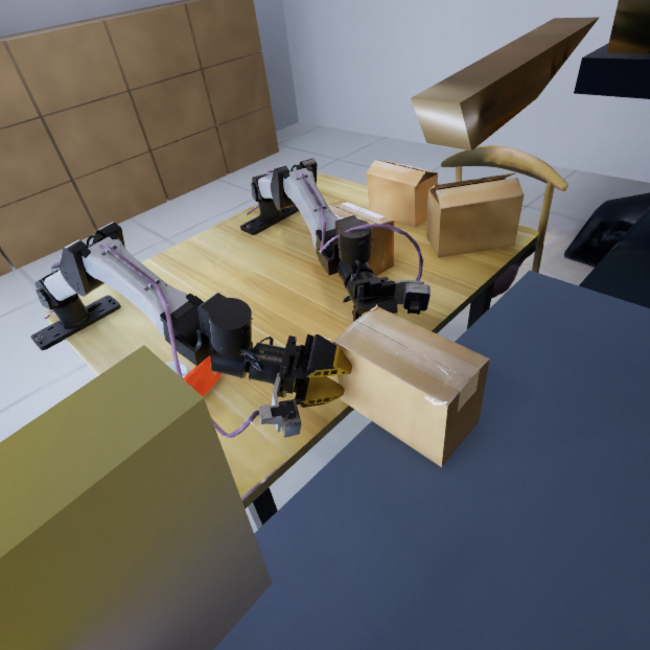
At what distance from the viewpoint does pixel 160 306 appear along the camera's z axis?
658mm

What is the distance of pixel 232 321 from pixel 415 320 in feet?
1.522

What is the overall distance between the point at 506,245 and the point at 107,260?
884 millimetres

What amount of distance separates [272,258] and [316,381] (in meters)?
0.568

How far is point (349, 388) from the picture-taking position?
2.221ft

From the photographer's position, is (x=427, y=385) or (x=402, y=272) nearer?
(x=427, y=385)

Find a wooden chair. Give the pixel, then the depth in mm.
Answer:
[539,167], 1514 mm

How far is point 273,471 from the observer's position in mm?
683

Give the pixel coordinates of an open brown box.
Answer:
(478, 229)

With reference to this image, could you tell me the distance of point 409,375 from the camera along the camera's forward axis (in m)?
0.569

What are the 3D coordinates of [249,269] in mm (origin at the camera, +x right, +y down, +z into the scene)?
(-198, -146, 1151)

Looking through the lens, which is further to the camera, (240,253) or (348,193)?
(348,193)

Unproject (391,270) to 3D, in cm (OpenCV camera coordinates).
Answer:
(16.0, -13.2, 107.5)

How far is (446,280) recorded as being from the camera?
1.018m

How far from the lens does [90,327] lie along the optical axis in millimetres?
1029

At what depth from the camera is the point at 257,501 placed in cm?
80.8

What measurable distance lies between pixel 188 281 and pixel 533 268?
1.314m

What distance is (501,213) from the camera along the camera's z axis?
1037 millimetres
